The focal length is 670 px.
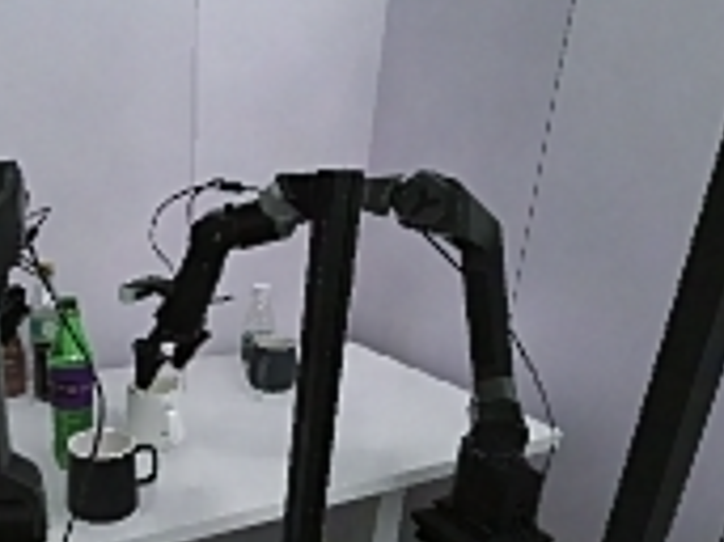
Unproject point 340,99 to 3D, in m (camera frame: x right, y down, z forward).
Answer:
(-0.081, -0.330, 1.495)

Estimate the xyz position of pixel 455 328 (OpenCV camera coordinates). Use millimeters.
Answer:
(140, 119, 1400)

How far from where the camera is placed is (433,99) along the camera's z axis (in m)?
1.436

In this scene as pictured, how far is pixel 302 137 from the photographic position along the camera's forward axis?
1.454 metres

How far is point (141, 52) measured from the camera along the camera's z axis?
1215 millimetres

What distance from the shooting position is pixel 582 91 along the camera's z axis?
48.41 inches

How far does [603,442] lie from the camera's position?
4.023ft

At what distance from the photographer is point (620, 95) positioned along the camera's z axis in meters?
1.199

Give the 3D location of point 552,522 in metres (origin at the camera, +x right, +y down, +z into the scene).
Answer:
(0.298, 0.445, 1.279)

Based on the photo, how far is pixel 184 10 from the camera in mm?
1257

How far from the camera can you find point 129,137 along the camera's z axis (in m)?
1.219

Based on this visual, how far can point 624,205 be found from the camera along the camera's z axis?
1.200 meters
